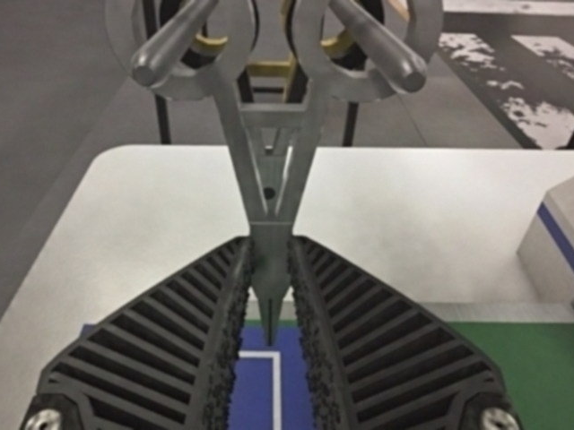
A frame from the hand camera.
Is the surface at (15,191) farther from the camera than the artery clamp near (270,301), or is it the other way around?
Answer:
The surface at (15,191)
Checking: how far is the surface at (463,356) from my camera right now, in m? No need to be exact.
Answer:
Around 0.07 meters
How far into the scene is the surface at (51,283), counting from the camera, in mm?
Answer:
Around 349 millimeters
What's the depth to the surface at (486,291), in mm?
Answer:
Around 365 millimeters
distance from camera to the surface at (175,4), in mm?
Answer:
Around 115 millimeters
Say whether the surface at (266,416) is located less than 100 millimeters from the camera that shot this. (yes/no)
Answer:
No
